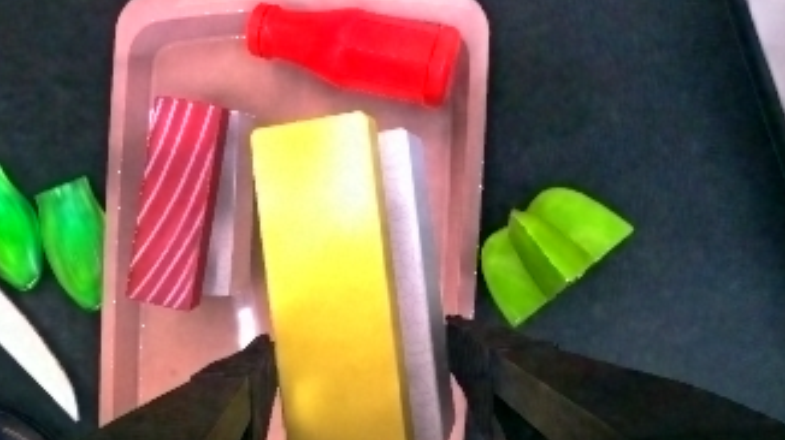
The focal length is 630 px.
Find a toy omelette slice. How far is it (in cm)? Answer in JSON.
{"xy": [355, 438], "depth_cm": 12.7}
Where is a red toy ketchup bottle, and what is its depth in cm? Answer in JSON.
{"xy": [362, 49], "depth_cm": 21.6}
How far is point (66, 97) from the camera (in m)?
0.28
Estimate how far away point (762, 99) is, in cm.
20.2
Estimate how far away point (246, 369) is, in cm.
12.4
